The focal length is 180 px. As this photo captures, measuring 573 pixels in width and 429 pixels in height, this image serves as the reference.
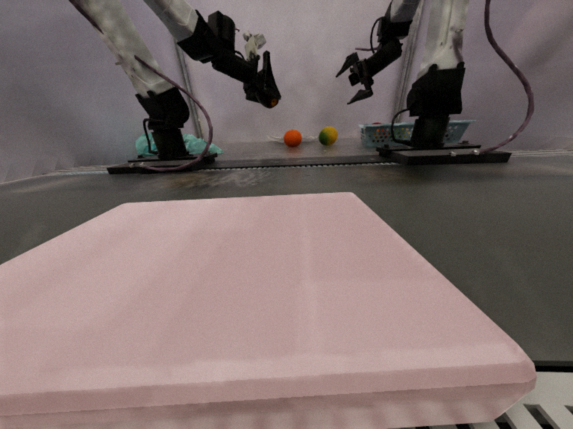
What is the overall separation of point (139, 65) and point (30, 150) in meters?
0.358

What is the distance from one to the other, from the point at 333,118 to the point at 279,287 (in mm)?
1252

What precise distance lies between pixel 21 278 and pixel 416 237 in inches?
8.27

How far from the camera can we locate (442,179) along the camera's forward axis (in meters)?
0.257

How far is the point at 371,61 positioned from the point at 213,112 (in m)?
0.910

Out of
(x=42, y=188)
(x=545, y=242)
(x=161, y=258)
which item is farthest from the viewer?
(x=42, y=188)

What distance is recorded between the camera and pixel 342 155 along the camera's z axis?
0.521 meters

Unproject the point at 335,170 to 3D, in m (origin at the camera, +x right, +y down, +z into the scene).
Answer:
(0.090, -0.080, 0.330)

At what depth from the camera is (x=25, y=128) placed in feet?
1.368

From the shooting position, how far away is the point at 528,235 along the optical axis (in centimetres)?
13.0

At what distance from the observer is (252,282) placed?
6.4 centimetres

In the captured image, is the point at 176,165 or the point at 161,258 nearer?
the point at 161,258

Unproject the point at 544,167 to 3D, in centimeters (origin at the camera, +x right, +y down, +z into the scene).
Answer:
(42.0, -7.6, 29.2)

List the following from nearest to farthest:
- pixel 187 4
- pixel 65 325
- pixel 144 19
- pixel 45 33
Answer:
pixel 65 325 < pixel 187 4 < pixel 45 33 < pixel 144 19

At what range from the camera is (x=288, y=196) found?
138 mm

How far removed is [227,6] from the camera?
904 millimetres

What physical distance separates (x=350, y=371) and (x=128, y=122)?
0.960m

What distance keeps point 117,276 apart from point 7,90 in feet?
2.289

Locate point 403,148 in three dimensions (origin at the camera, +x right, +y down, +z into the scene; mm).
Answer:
(261, -148, 402)

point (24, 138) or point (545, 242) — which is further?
point (24, 138)

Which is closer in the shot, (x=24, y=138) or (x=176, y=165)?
(x=176, y=165)

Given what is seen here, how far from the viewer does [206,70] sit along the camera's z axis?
1023mm

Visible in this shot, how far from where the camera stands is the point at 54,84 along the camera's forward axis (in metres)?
0.469
